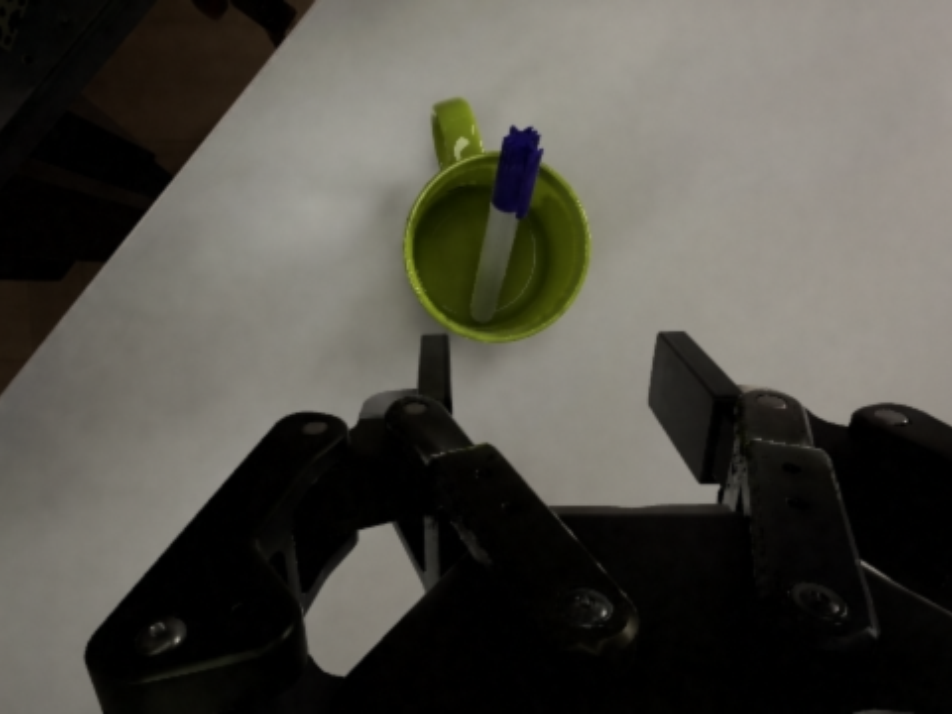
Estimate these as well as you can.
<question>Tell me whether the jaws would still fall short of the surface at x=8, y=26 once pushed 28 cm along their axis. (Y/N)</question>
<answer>N</answer>
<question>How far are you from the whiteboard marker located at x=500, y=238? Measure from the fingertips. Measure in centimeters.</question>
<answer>15.0</answer>
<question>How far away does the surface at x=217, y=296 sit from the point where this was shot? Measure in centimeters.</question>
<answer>38.5</answer>
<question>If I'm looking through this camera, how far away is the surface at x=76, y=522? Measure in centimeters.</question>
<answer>39.8</answer>
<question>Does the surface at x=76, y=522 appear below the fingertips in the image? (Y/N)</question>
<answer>Y</answer>
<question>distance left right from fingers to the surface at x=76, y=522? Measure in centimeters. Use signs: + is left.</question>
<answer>25.2</answer>
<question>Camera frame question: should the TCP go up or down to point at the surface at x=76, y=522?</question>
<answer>down</answer>
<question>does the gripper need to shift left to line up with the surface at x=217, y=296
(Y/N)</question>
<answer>Y</answer>
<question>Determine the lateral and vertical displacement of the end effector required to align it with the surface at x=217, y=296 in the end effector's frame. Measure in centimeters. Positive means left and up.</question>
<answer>16.1, -5.5</answer>
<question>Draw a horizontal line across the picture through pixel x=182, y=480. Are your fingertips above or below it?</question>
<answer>above</answer>
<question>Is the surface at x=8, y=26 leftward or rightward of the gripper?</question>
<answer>left</answer>
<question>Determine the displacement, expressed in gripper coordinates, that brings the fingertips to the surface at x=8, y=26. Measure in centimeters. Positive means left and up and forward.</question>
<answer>25.1, 8.9, 21.5</answer>
